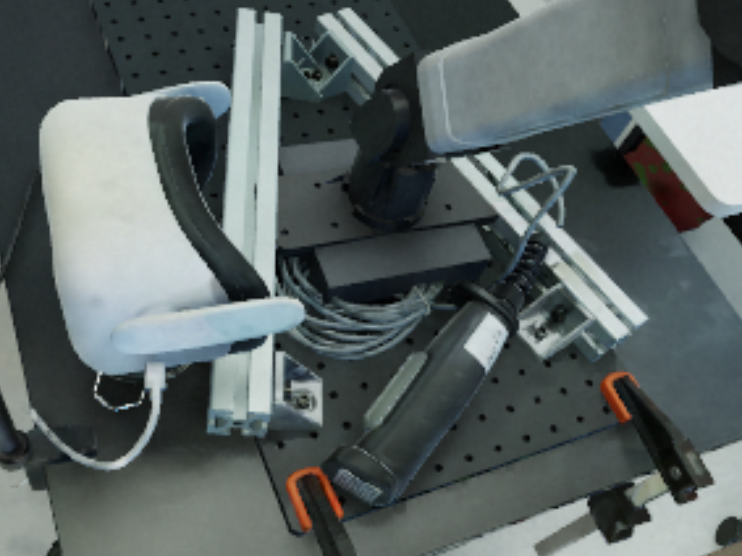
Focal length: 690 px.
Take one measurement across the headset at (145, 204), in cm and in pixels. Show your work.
Actual size ~ 16.1 cm
Edge pixels: (108, 97), (200, 361)
Size in the image = sqrt((200 - 108)**2 + (361 - 97)**2) = 280 px
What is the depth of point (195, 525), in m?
0.451
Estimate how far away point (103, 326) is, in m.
0.354
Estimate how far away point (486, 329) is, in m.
0.490
